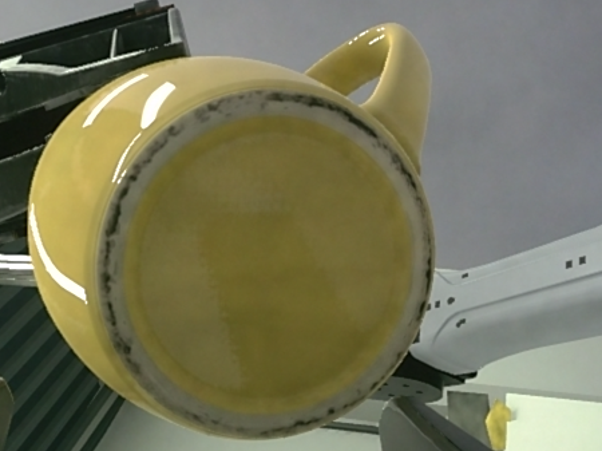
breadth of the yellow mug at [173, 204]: 7.0 centimetres
